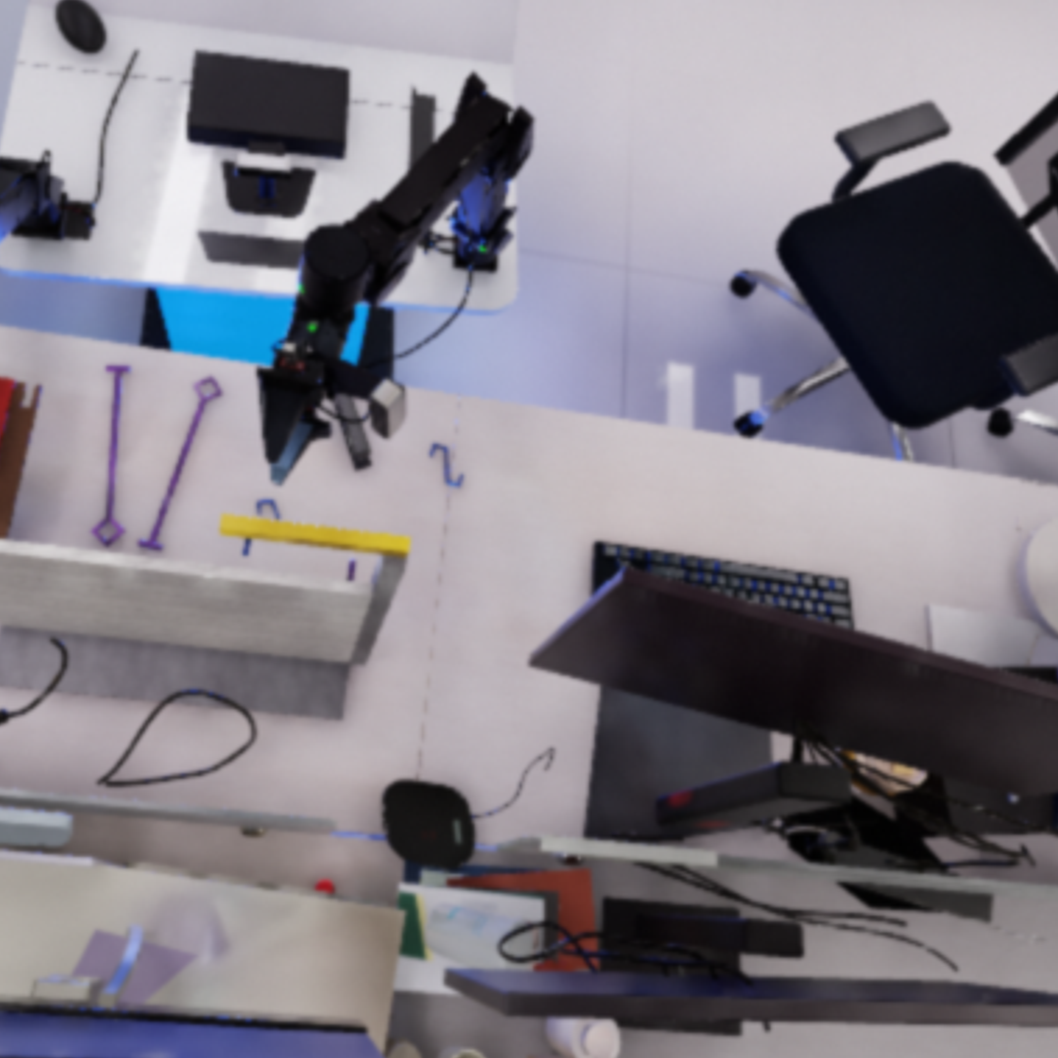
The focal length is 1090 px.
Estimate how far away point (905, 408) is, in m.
2.039
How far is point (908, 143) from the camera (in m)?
2.042
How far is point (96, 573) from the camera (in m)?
1.041
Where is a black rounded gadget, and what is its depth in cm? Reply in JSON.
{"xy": [439, 830], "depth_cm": 125.9}
